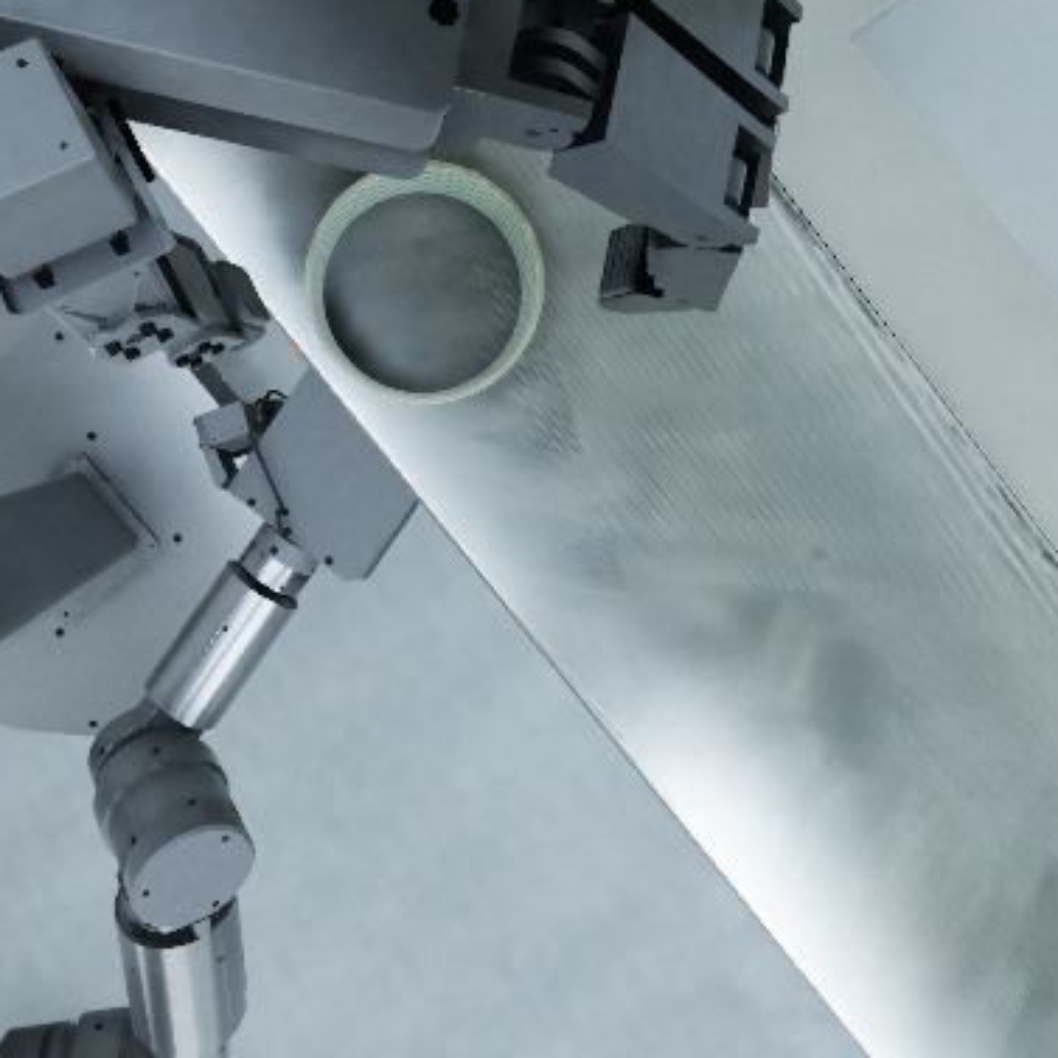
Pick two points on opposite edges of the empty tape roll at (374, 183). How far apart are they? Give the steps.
True size ≈ 8.2 cm
Edge pixels: (305, 282), (544, 282)
Apparent size = 544 - 305 = 239 px
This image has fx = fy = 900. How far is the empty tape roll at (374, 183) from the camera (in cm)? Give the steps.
Depth = focal length · true size / apparent size = 900 · 8.2 / 239 = 30.9 cm
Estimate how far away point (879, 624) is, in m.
0.363
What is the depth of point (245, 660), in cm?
52.4
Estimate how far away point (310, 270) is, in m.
0.304
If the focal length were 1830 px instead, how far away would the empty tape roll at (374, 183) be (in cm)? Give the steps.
Depth = focal length · true size / apparent size = 1830 · 8.2 / 239 = 62.8 cm
